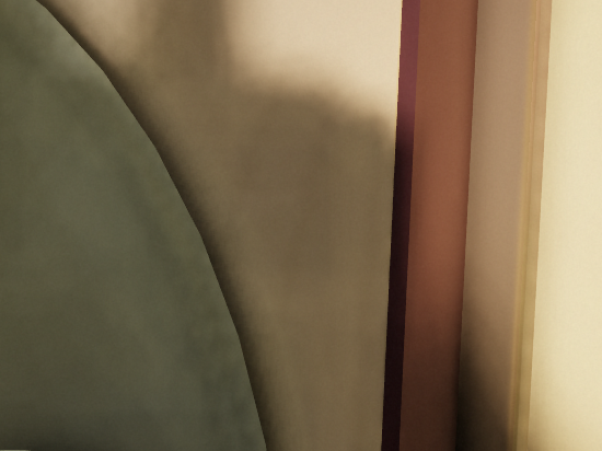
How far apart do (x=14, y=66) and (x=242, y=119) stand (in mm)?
57

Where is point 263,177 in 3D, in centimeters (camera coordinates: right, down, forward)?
(-0.8, -0.9, 17.7)

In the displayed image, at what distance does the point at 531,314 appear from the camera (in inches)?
8.09

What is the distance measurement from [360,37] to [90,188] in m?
0.07

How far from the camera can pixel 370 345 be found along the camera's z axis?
168mm

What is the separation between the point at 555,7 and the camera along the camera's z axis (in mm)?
214

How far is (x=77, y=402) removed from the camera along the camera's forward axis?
0.624 ft

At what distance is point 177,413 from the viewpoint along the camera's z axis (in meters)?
0.18

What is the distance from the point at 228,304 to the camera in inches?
7.12

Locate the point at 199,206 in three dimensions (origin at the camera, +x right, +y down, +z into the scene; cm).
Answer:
(-2.1, -0.4, 18.4)

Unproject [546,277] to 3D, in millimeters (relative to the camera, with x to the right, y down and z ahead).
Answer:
(58, 12, 215)

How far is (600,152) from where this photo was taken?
0.21 m

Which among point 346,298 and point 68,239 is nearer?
point 346,298

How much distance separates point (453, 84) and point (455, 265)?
0.126ft

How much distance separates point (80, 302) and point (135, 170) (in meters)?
0.03

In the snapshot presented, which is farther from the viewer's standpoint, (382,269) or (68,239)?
(68,239)

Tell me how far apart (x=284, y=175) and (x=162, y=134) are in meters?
0.03

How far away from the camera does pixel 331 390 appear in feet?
0.56

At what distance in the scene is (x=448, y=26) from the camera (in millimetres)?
180

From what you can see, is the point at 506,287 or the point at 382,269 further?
the point at 506,287

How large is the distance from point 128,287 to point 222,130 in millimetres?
38
